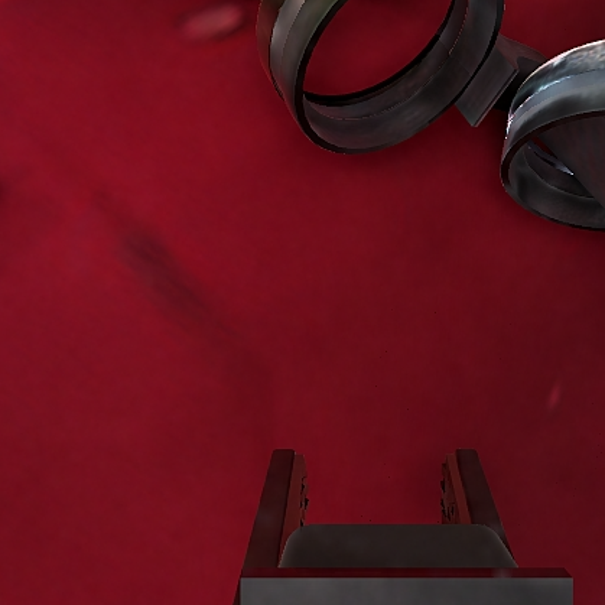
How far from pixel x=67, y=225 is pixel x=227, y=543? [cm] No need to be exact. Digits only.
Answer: 11
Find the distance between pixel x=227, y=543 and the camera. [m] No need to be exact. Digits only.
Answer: 0.18
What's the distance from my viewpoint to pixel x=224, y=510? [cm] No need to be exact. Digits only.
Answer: 18
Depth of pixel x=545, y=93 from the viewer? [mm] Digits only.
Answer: 171
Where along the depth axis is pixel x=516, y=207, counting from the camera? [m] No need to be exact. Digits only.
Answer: 0.22
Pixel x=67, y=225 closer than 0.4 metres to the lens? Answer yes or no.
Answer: Yes
